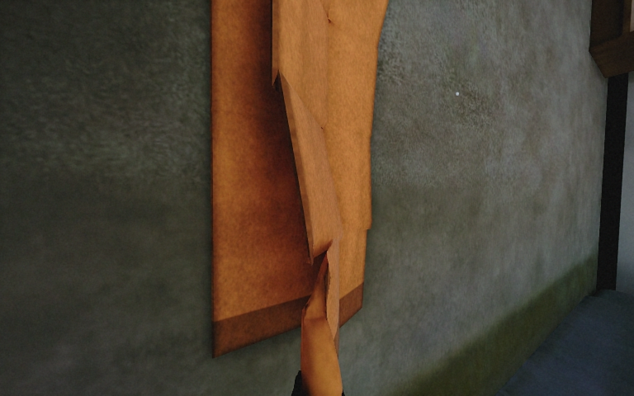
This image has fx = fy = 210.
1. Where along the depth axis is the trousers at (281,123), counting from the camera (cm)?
15.2cm
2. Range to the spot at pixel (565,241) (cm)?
61.0cm
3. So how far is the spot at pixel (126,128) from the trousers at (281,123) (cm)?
8.7cm
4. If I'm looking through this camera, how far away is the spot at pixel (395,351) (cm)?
23.3cm
